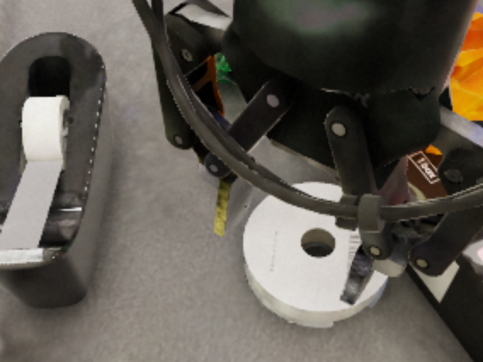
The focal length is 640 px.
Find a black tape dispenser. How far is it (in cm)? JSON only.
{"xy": [43, 255], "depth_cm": 29.2}
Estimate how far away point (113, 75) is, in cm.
45.3
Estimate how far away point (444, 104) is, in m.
0.213
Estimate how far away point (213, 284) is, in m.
0.359
